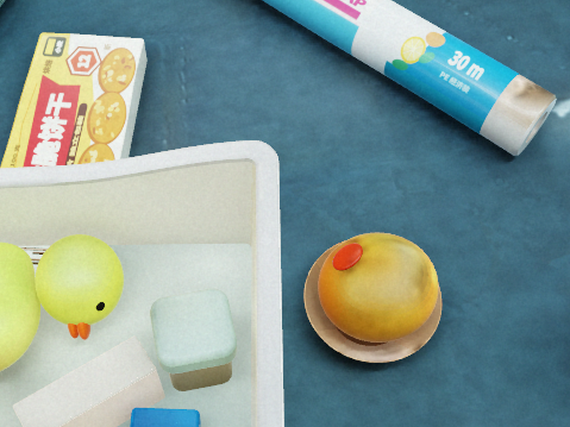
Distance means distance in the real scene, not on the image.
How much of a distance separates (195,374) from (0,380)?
7.0 cm

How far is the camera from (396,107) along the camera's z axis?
0.556 metres

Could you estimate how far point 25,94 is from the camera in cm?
52.1

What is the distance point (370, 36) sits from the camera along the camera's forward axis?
0.540 m

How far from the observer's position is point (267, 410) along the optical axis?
0.196 m

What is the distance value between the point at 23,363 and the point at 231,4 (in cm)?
40.6

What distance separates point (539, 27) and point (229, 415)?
456 mm

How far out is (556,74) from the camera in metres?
0.577

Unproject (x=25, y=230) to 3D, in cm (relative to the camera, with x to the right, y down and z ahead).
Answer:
(-9.3, 0.6, 27.0)

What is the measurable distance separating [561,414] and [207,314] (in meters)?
0.297

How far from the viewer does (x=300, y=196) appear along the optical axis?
51.5cm

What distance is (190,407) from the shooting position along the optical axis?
0.251m

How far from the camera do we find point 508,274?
1.615ft

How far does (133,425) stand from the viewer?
23.6cm

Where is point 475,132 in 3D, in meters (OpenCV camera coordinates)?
(0.132, -0.055, 0.548)

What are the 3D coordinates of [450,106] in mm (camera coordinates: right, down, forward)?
(111, -71, 530)

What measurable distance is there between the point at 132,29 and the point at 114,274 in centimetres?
37.0
